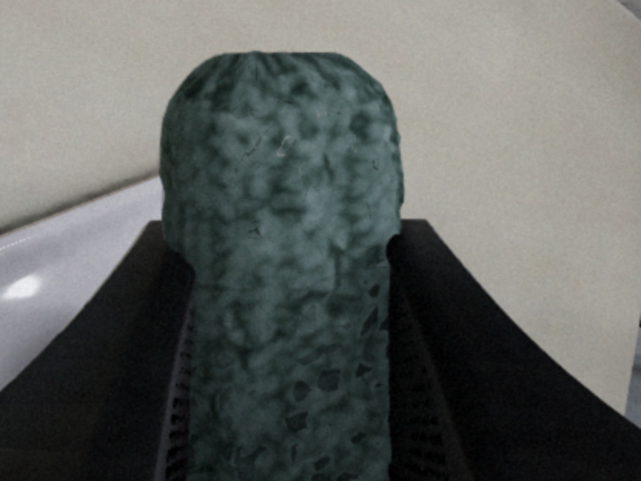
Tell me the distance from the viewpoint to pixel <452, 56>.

58.3 centimeters.

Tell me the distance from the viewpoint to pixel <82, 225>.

36.8 centimeters.

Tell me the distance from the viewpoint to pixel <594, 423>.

7.1 centimeters.

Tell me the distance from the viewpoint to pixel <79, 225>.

36.6 centimeters.

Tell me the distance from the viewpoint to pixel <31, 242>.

34.9 centimeters.

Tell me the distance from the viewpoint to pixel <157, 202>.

40.4 centimeters.

